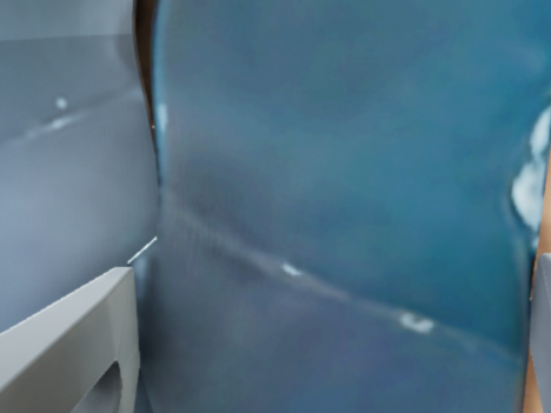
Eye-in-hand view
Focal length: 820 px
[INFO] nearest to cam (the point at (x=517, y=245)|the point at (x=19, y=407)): The point at (x=19, y=407).
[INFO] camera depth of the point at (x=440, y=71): 4 inches.
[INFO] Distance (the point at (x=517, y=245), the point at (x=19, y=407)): 3 inches.
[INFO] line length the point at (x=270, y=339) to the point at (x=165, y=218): 1 inch.
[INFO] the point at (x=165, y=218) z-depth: 5 inches.
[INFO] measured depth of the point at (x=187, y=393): 5 inches.
